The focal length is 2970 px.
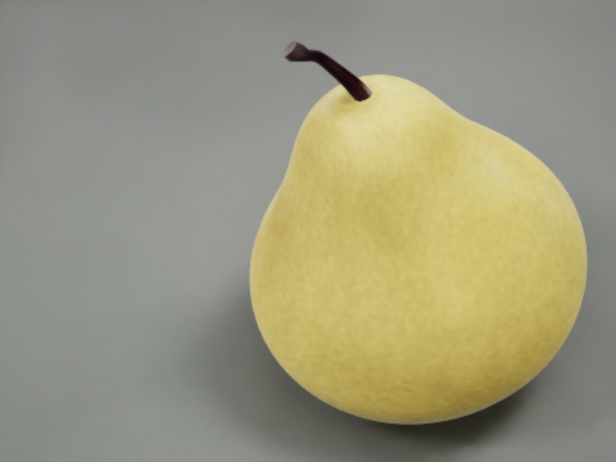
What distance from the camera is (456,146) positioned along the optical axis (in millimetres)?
634

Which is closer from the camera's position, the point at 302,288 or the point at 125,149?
the point at 302,288

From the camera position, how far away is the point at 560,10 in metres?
0.780

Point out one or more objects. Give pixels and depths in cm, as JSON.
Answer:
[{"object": "yellow pear", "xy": [410, 241], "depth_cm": 63.1}]

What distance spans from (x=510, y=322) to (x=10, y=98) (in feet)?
0.588

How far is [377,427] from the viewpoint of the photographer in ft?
2.214

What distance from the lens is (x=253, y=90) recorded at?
0.761 metres

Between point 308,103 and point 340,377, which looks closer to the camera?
point 340,377

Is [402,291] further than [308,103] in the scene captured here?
No

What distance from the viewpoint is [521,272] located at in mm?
640

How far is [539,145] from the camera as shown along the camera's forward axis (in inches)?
29.23

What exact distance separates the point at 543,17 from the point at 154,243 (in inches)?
5.06

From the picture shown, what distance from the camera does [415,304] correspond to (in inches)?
25.02

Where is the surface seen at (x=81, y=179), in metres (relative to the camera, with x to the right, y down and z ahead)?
(-0.056, -0.013, 0.739)

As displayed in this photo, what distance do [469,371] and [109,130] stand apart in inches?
5.89

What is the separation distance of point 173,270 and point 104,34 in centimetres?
9.2

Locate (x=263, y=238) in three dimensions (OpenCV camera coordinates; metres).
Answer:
(-0.010, 0.002, 0.658)

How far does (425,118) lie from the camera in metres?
0.629
